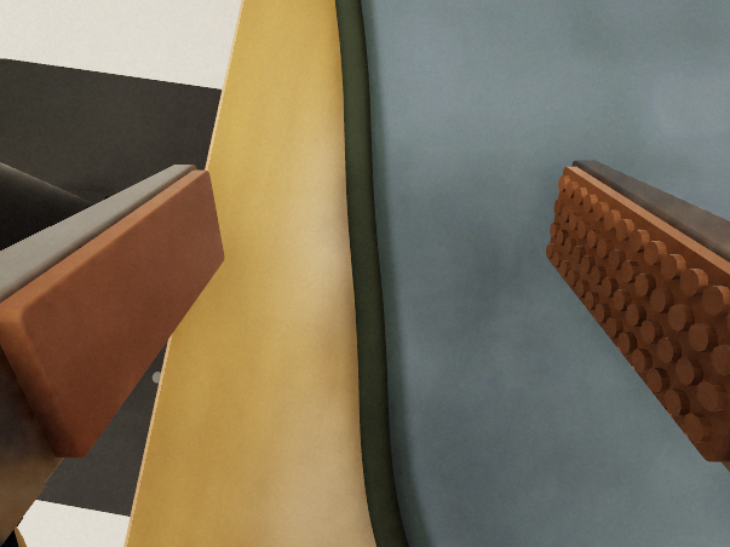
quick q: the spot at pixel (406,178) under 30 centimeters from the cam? yes
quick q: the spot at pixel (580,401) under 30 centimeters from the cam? yes
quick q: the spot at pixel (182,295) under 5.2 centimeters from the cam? no
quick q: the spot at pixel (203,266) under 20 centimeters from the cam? yes
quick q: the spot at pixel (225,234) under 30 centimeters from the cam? yes
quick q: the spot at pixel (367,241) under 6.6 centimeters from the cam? no
